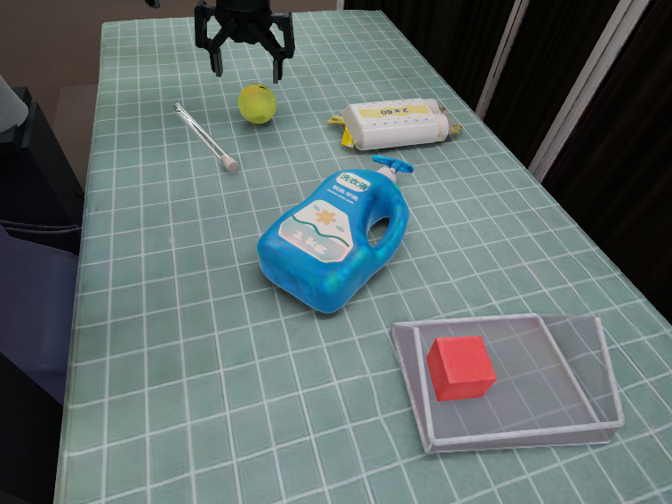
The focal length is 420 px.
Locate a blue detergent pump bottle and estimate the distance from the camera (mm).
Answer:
(318,239), 488 mm

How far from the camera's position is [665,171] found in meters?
0.780

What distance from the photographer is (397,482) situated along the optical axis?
1.300 feet

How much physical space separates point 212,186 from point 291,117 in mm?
227

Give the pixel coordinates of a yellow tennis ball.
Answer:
(262, 100)

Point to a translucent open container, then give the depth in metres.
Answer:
(573,404), 0.455 metres

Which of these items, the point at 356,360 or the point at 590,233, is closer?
the point at 356,360

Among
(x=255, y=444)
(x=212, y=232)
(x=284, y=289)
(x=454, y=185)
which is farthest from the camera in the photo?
(x=454, y=185)

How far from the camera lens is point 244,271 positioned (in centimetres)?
54.4

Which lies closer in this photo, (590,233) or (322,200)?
(322,200)

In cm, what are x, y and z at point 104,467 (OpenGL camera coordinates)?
(-21.4, -19.8, -38.8)

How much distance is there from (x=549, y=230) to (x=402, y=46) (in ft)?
2.026

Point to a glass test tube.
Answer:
[206,140]

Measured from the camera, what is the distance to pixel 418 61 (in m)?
0.962

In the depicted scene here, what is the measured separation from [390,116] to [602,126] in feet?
1.342

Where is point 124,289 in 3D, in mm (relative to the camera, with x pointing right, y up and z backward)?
(-259, -46, -514)

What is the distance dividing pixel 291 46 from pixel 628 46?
55.1 cm

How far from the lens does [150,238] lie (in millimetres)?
569

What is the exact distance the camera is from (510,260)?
1.922 feet

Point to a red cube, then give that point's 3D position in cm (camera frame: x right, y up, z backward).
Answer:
(466,365), at (13.1, -11.4, -42.3)

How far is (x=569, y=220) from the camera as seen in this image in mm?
649

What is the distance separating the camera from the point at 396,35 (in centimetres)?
105.1
